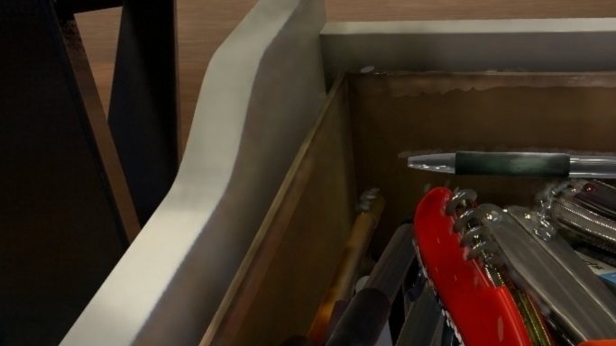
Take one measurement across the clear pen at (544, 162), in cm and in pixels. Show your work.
Real span ≈ 1.1 cm
Edge pixels: (544, 178), (545, 146)
Apparent span = √((545 − 544)² + (178 − 146)²) = 32 px
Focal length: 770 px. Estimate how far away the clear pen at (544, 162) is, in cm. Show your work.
Distance from the camera = focal length × real span ÷ apparent span = 770 × 1.1 ÷ 32 = 26.5 cm
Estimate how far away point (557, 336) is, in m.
0.212
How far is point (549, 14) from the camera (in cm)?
146.7
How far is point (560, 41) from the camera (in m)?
0.266
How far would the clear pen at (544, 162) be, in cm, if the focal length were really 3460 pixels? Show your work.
Distance from the camera = focal length × real span ÷ apparent span = 3460 × 1.1 ÷ 32 = 118.9 cm
